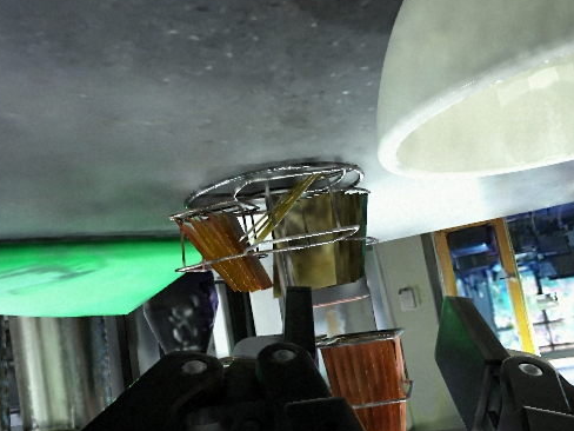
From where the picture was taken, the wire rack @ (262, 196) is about 17 inches away.
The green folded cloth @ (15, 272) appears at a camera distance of 20 inches.
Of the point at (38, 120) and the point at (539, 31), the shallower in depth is the point at (539, 31).
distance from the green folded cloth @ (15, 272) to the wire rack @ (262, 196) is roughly 9 inches
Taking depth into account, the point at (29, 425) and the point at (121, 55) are 32 inches apart.
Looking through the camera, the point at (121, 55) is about 9 inches away.
